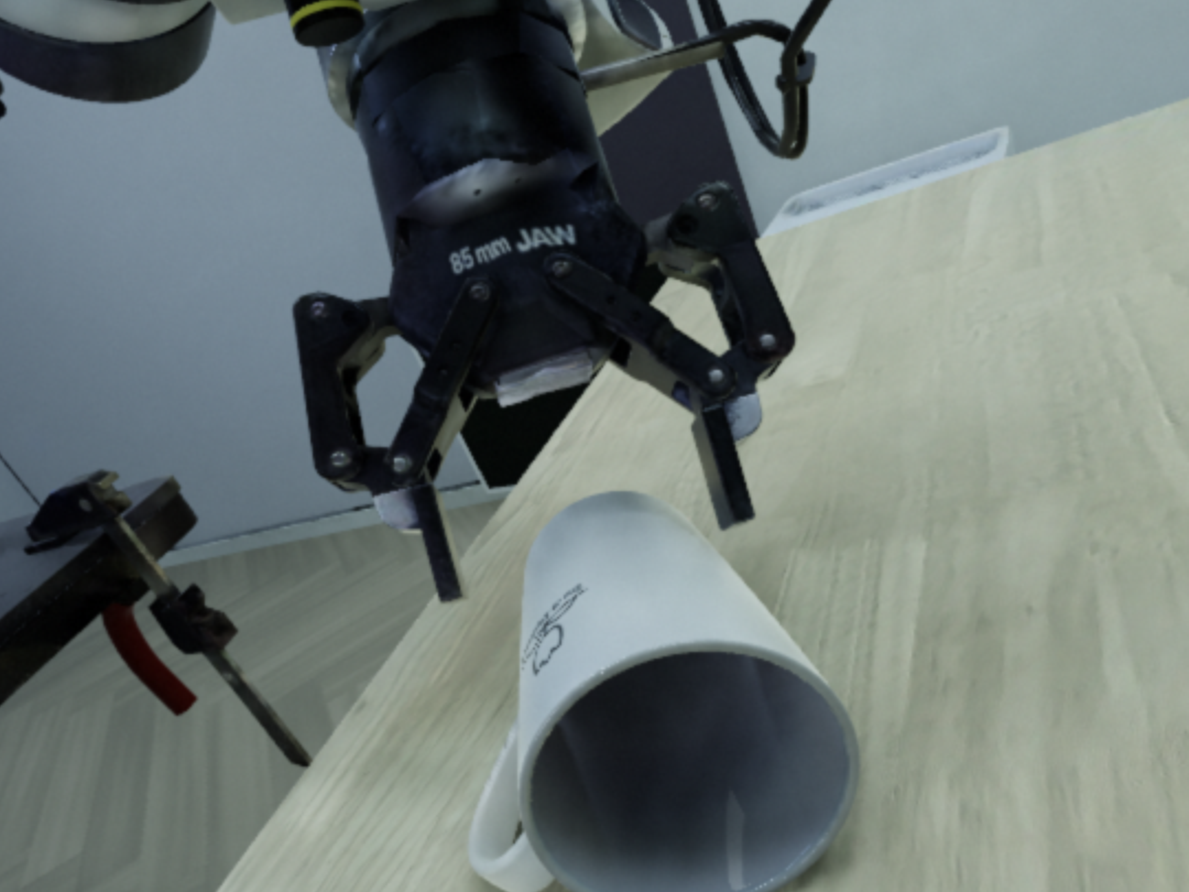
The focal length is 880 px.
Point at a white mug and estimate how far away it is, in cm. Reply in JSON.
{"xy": [624, 675], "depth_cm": 32.5}
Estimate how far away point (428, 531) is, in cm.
26.7
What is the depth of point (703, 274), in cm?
28.6
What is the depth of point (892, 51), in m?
1.438
